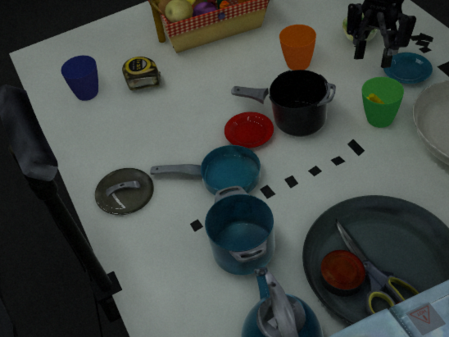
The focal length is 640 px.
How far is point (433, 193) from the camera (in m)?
1.14
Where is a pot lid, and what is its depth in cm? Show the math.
Pixel: (117, 197)
Edge pixels: (95, 191), (153, 191)
Size in pixels = 153 − 95 = 58 px
Physical size ≈ 11.5 cm
Distance = focal length × physical size / size in pixels = 640 × 11.5 / 58 = 126.9 cm
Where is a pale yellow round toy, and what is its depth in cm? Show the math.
Pixel: (173, 11)
Edge pixels: (165, 13), (191, 5)
Size in pixels = √((191 − 165)² + (13 − 5)²) = 27 px
Physical size ≈ 6.1 cm
Distance = focal length × physical size / size in pixels = 640 × 6.1 / 27 = 144.6 cm
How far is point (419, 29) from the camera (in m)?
1.46
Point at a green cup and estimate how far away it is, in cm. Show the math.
Pixel: (374, 110)
Edge pixels: (382, 77), (382, 127)
Size in pixels = 127 − 77 = 50 px
Physical size ≈ 9.9 cm
Distance = focal length × physical size / size in pixels = 640 × 9.9 / 50 = 126.7 cm
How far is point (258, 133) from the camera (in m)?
1.29
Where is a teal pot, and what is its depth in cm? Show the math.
Pixel: (229, 234)
Edge pixels: (230, 187), (252, 273)
Size in pixels = √((252 − 230)² + (273 − 187)²) = 89 px
Physical size ≈ 14.9 cm
Distance = focal length × physical size / size in pixels = 640 × 14.9 / 89 = 107.1 cm
